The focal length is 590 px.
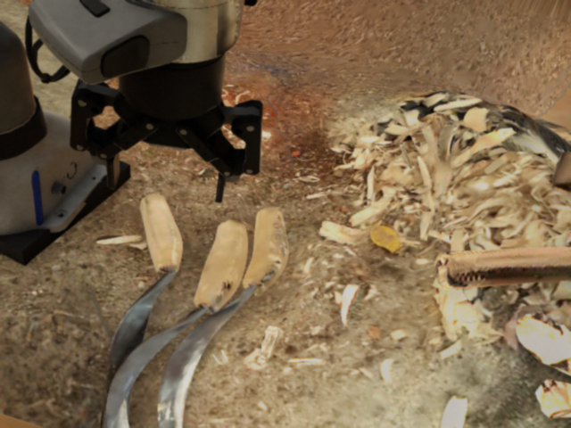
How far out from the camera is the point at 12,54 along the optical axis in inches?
24.10

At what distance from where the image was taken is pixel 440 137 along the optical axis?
898 mm

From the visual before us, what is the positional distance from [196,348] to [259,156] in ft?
0.903

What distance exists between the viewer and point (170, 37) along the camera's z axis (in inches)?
13.80

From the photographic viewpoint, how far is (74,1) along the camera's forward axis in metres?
0.347

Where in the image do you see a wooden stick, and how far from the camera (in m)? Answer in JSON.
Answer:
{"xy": [503, 263], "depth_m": 0.618}

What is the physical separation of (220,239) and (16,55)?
0.997ft

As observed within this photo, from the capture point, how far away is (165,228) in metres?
0.740

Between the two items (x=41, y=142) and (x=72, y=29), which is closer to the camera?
(x=72, y=29)

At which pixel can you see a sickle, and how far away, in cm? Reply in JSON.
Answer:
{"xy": [258, 275], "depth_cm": 71.6}

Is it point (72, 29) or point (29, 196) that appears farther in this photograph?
point (29, 196)

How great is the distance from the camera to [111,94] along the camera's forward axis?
44.3cm

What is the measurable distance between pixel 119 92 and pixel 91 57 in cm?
10.6

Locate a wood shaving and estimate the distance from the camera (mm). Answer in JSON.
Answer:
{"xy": [447, 147], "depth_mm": 878}

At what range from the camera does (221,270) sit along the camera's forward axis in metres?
0.695

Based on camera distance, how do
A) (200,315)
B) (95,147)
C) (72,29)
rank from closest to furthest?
(72,29), (95,147), (200,315)

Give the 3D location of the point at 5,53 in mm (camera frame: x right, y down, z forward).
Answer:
(-285, -163, 603)

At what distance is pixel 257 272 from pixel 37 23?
430 mm

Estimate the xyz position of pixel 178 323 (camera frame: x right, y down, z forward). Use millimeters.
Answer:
(-119, 123, 665)

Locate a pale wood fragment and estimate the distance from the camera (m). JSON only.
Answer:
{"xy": [529, 333], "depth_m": 0.639}

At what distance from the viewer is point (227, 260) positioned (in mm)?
707
